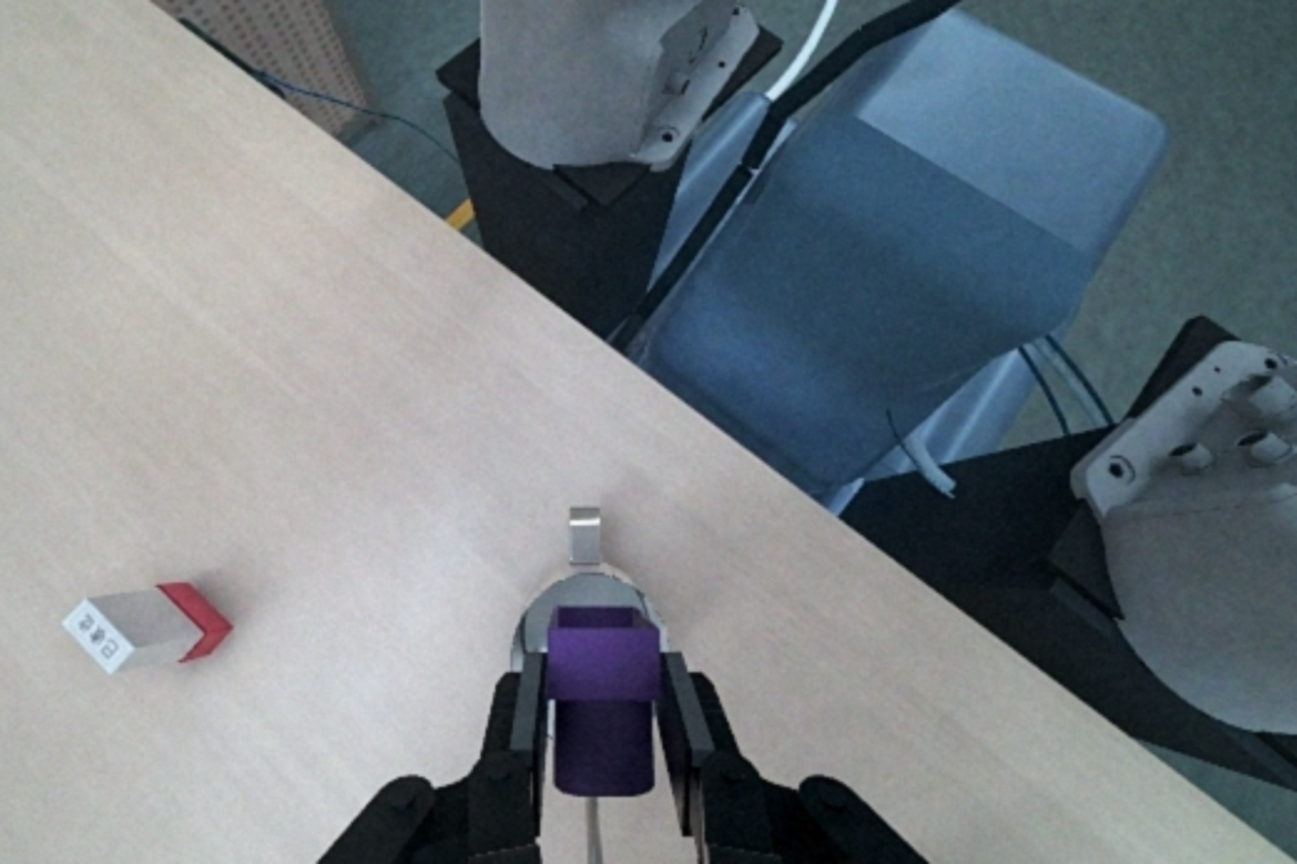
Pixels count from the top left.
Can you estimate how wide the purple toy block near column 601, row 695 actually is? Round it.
I'd estimate 0.03 m.

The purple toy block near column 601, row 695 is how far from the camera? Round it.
Depth: 0.15 m.

